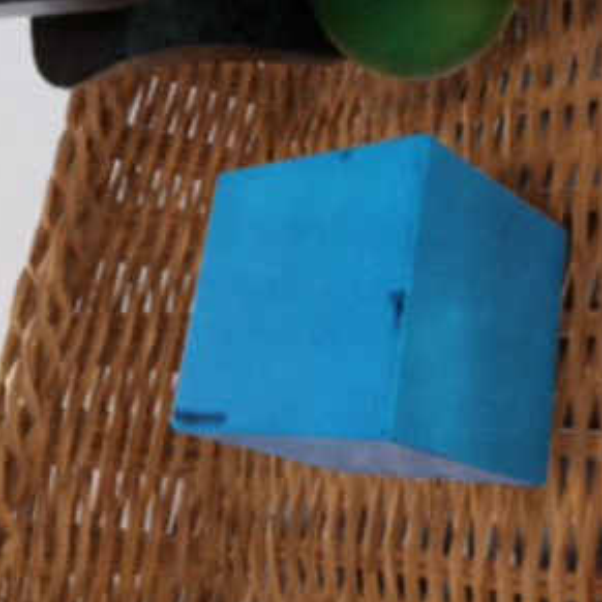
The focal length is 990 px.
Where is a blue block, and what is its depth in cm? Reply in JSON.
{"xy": [418, 358], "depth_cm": 15.4}
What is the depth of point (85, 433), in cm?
22.8
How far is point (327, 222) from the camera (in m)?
0.17
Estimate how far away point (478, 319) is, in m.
0.17
